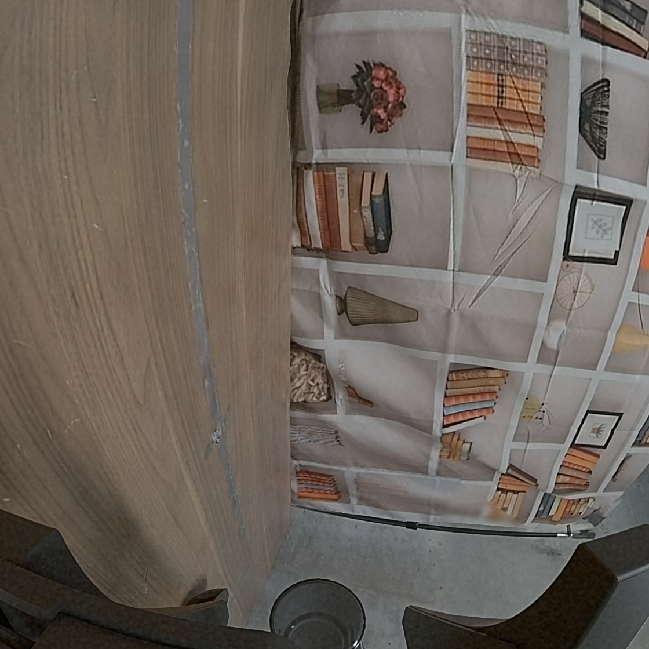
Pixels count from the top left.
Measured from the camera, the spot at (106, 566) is 236mm away.
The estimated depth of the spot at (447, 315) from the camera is 566mm.
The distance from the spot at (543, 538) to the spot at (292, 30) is 1422mm.
